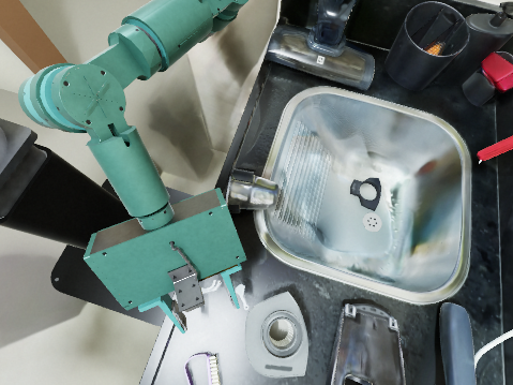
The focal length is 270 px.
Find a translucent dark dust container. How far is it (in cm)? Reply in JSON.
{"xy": [365, 329], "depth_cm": 42.6}
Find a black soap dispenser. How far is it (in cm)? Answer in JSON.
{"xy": [491, 40], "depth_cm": 57.0}
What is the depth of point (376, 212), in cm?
77.0
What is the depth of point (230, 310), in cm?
47.9
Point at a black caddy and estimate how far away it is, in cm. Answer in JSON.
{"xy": [408, 43], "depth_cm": 59.8}
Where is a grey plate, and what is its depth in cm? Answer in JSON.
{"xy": [372, 205], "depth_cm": 76.8}
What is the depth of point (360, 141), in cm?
79.0
